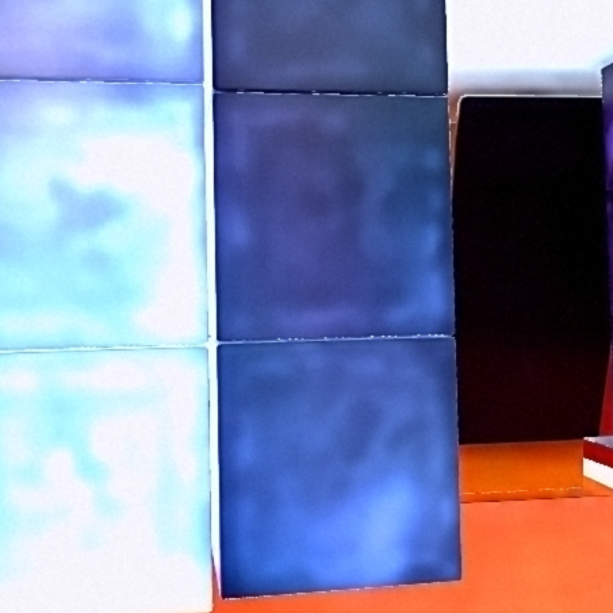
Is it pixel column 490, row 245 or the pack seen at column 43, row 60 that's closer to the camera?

pack seen at column 43, row 60

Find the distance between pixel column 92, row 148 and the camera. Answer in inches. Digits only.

5.8

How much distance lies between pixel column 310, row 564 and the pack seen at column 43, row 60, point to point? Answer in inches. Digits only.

3.8

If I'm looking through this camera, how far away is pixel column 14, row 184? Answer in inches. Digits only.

5.7

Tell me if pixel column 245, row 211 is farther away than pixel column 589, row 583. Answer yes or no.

No

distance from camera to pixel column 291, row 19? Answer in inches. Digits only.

6.2

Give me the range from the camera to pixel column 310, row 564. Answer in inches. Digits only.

6.2

